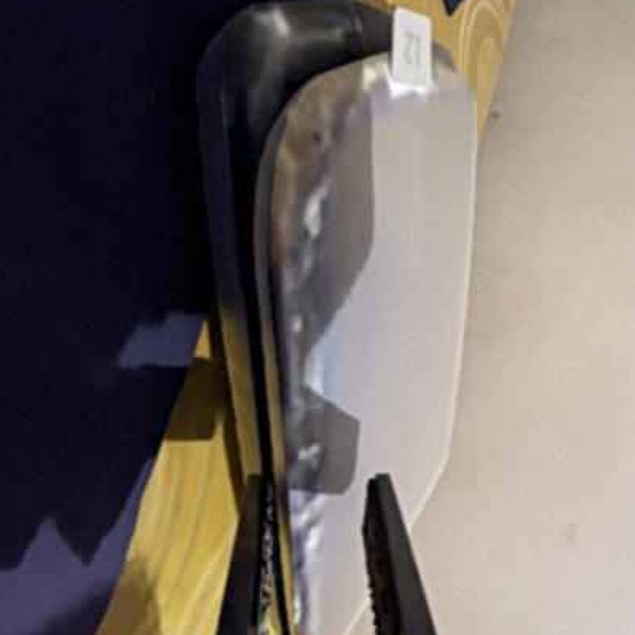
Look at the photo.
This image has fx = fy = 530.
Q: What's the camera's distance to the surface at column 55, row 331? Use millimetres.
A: 102 mm
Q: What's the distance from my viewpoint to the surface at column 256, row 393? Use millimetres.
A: 137 mm
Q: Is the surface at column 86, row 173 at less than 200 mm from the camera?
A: yes
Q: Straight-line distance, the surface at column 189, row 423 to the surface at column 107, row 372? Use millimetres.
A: 46 mm
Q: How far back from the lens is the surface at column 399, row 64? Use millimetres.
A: 137 mm
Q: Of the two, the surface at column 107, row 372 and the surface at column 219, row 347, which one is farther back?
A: the surface at column 219, row 347
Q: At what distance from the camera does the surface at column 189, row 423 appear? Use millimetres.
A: 158 mm
